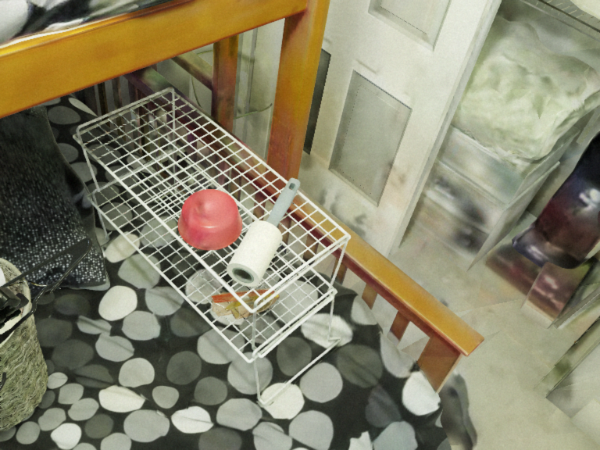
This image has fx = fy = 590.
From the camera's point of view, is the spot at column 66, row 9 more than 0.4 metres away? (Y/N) Y
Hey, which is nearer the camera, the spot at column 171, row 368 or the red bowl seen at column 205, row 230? the red bowl seen at column 205, row 230
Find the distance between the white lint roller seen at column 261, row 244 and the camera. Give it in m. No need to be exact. around 1.01 metres
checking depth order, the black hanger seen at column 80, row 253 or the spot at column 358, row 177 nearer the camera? the black hanger seen at column 80, row 253
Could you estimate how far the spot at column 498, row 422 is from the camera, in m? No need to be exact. around 2.17 metres
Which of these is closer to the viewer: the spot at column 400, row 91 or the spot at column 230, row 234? the spot at column 230, row 234
